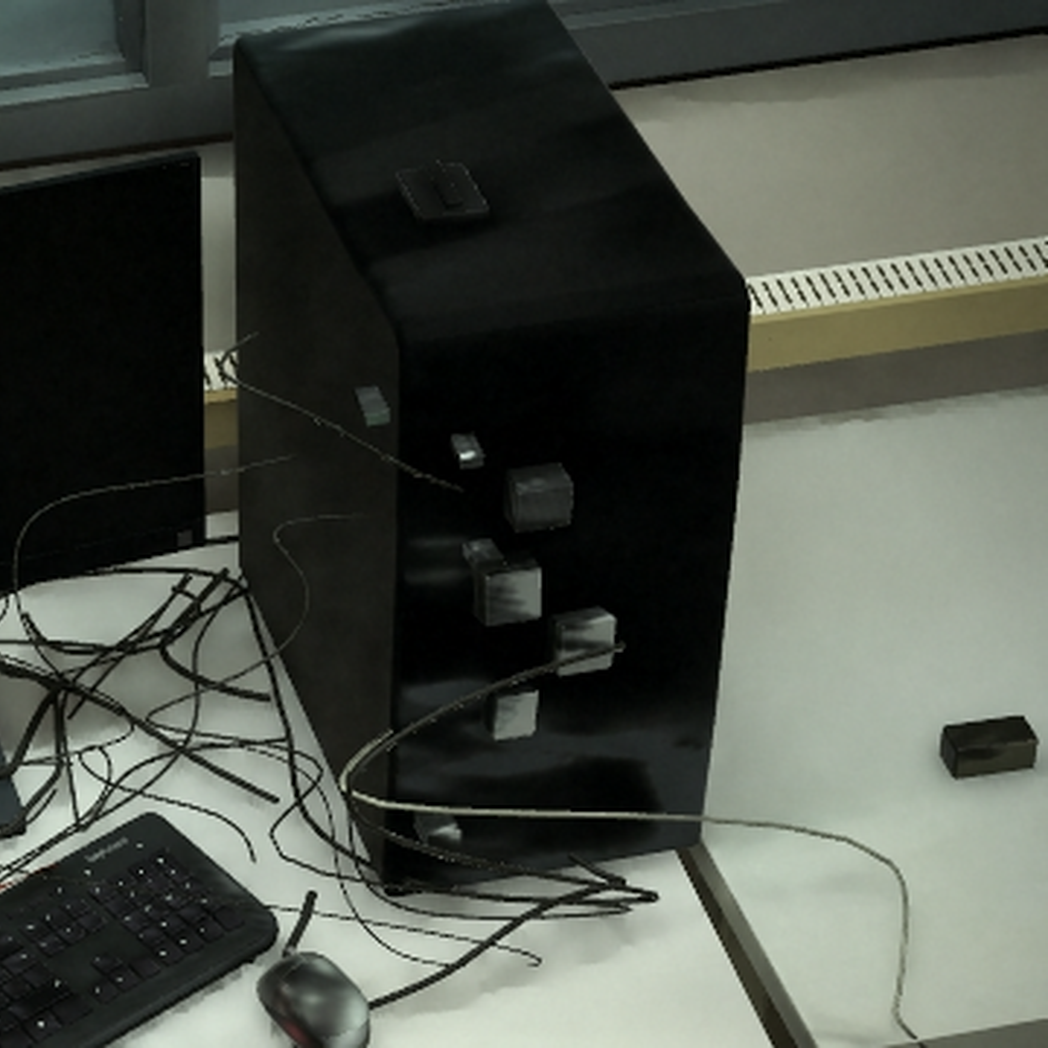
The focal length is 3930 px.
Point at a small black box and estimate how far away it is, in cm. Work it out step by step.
Location: (982, 746)
Edges: (940, 754), (1039, 740)
Size in the image = √((1039 - 940)² + (754 - 740)²) = 100 px
True size ≈ 7.4 cm
Depth = focal length × true size / size in the image = 3930 × 7.4 / 100 = 290.8 cm
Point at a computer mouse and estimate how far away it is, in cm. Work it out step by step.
Location: (301, 999)
Edges: (286, 1036), (347, 975)
Size in the image = √((347 - 286)² + (1036 - 975)²) = 86 px
True size ≈ 6.1 cm
Depth = focal length × true size / size in the image = 3930 × 6.1 / 86 = 278.8 cm
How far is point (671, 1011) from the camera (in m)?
2.79
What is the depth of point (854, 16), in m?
3.15
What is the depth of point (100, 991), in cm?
278.2
